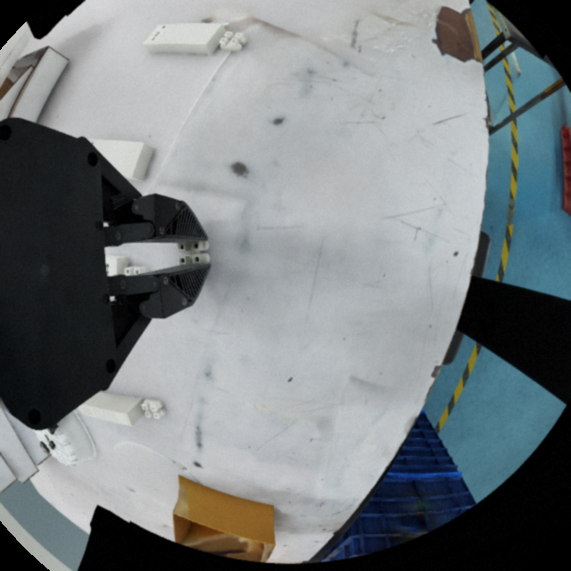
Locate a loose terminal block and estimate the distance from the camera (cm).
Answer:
[185,260], 18.5 cm

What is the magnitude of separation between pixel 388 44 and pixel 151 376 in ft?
1.42

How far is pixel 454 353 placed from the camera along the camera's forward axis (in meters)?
0.85

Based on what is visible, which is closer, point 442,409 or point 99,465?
point 99,465

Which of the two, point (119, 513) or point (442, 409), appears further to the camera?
point (442, 409)

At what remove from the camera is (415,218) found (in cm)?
18.9

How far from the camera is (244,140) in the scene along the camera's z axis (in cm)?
19.3

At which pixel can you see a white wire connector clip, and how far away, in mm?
(235, 40), 164 mm

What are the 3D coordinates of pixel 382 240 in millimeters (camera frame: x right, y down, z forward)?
(79, -37, 195)

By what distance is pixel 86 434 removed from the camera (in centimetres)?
27.0

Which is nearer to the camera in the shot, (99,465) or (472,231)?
(472,231)

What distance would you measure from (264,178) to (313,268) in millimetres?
84

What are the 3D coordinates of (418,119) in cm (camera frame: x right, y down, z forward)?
(12.0, -14.9, 17.4)

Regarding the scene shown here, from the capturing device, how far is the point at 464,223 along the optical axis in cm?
18.4

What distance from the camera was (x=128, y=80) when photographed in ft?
0.63

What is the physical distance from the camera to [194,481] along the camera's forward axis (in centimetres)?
26.2

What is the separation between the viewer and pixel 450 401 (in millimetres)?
1098

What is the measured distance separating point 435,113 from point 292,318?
234mm

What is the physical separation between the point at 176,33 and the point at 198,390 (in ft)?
1.27
